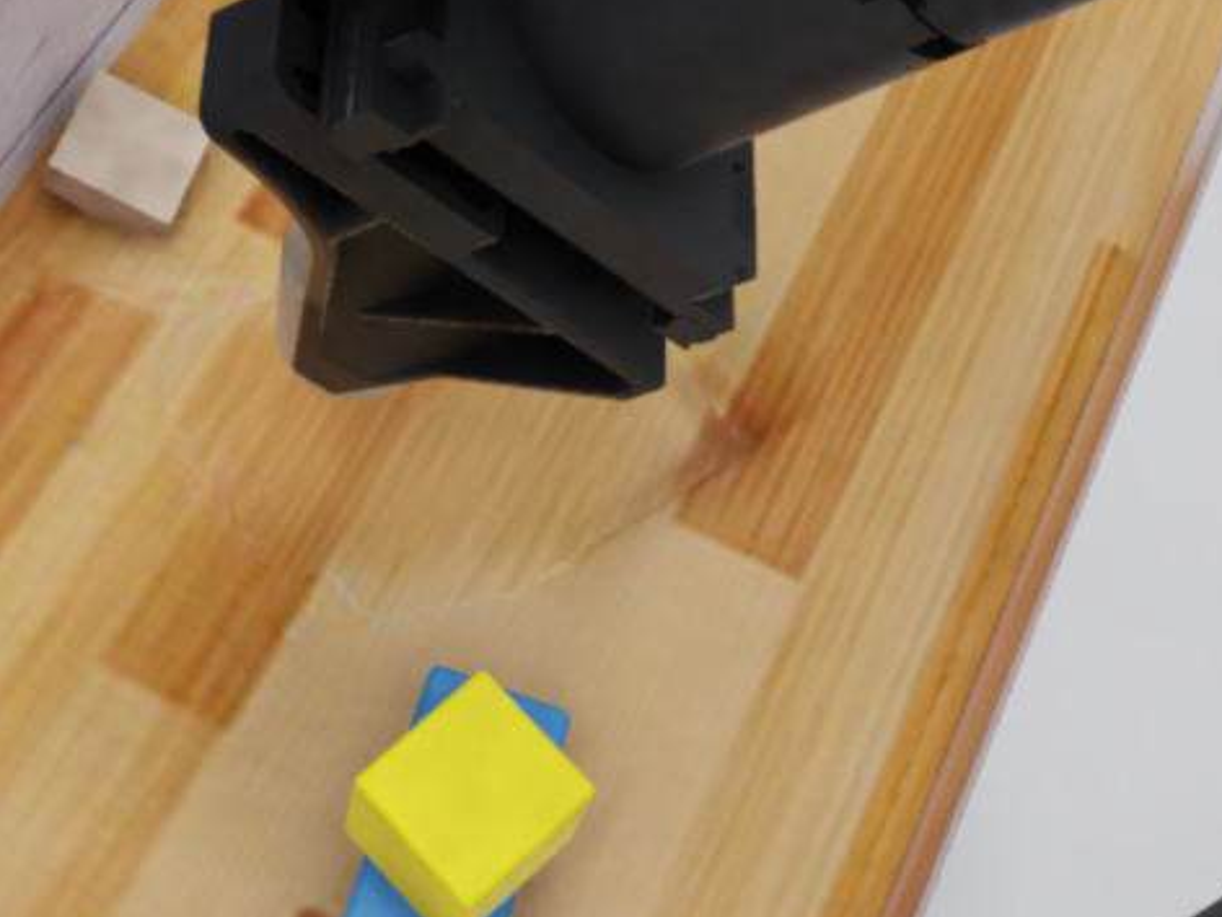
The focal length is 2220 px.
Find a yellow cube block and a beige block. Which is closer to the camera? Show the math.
Yellow cube block: at (467, 840), depth ≈ 39.7 cm
Beige block: at (125, 148), depth ≈ 51.8 cm
Comparison: 39.7 < 51.8
Answer: yellow cube block
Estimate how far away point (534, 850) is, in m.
0.399
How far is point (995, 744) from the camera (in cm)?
126.4
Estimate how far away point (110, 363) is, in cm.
50.4
